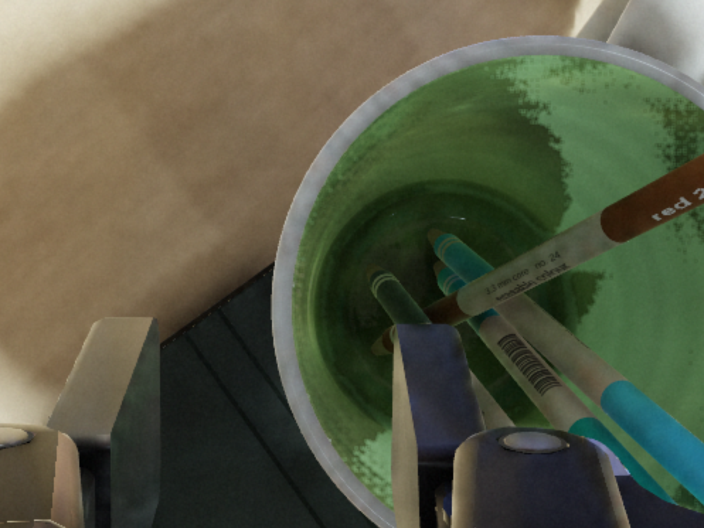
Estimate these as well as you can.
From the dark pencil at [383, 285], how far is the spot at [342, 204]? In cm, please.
2.9 centimeters
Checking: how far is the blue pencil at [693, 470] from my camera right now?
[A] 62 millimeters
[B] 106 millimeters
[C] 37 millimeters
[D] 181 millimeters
D
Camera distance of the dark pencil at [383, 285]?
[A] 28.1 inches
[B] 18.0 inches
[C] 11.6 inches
C
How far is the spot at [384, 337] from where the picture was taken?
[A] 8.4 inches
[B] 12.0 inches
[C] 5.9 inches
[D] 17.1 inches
B
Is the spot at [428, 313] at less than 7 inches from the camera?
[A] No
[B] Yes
A
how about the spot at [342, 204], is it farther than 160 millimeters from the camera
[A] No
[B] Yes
B
